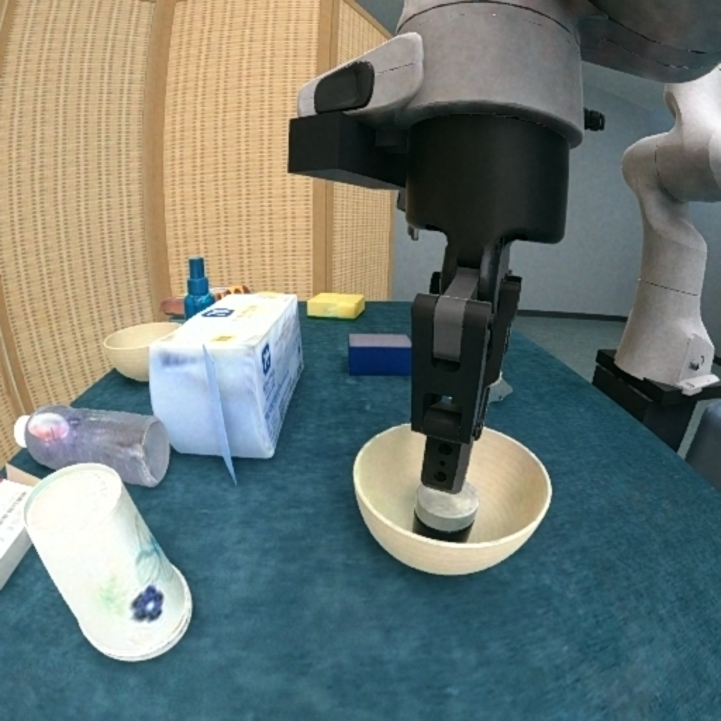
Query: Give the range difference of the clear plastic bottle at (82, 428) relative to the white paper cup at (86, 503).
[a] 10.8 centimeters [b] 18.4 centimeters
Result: [a] 10.8 centimeters
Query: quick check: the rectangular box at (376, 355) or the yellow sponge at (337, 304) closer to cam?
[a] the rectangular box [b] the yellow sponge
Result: [a] the rectangular box
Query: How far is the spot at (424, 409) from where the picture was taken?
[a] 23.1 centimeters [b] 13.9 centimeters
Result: [b] 13.9 centimeters
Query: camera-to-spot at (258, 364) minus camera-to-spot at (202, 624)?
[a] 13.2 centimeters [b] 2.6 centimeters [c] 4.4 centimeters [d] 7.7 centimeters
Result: [a] 13.2 centimeters
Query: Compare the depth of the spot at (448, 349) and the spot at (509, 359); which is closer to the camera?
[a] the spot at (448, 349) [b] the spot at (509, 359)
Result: [a] the spot at (448, 349)
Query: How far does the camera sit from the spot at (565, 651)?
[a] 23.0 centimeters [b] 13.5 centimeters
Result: [b] 13.5 centimeters
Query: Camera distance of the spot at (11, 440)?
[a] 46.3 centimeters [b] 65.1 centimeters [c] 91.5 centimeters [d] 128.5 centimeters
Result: [b] 65.1 centimeters
